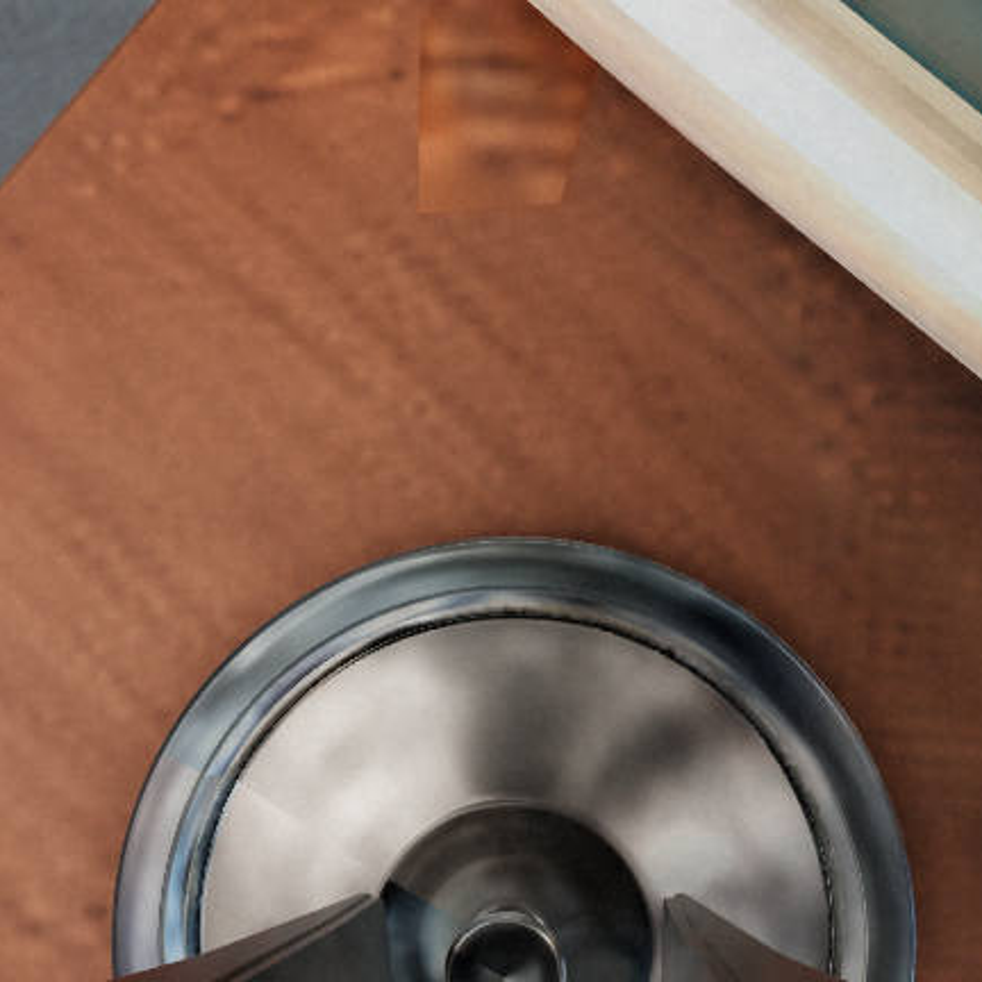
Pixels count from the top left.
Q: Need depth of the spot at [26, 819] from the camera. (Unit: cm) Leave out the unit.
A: 13.7
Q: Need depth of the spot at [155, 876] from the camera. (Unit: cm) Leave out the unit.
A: 13.3
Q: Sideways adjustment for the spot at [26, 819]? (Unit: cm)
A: 6.5 to the left
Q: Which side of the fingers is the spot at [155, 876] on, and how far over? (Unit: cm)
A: 4.6 to the left
